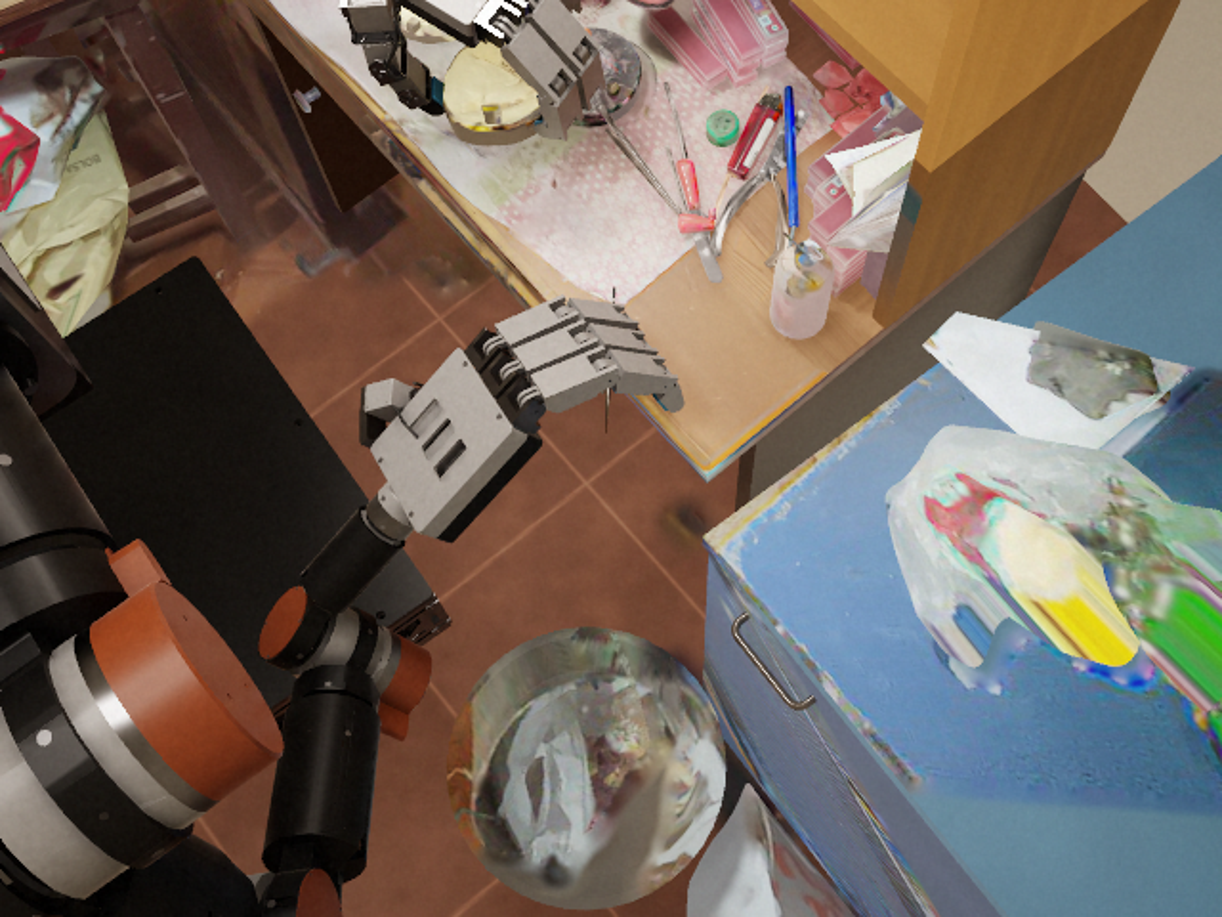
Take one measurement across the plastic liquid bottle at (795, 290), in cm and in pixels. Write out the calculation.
Actual size ≈ 4.6 cm
Edge pixels: (773, 288), (830, 295)
Size in pixels = √((830 − 773)² + (295 − 288)²) = 57 px
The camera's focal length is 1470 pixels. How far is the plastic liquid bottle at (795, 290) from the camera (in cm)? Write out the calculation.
Depth = focal length × actual size / size in pixels = 1470 × 4.6 / 57 = 118.6 cm
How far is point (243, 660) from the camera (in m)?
1.558
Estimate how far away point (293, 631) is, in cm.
116.6
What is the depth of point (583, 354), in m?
1.107
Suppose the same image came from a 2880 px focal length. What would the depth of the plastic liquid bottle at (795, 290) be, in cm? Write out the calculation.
Depth = focal length × actual size / size in pixels = 2880 × 4.6 / 57 = 232.4 cm
